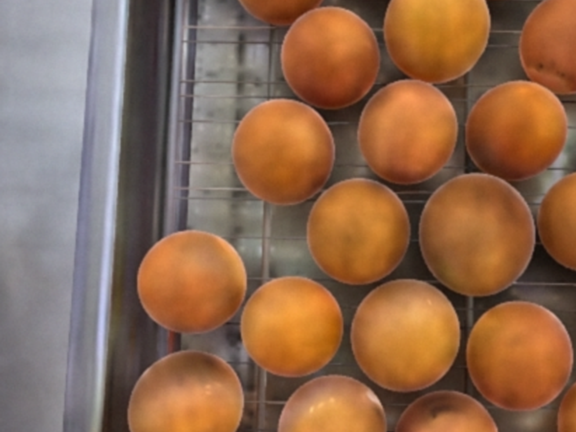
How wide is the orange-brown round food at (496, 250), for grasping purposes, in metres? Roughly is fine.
0.04 m.
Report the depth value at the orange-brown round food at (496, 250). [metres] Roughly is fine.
0.21 m.
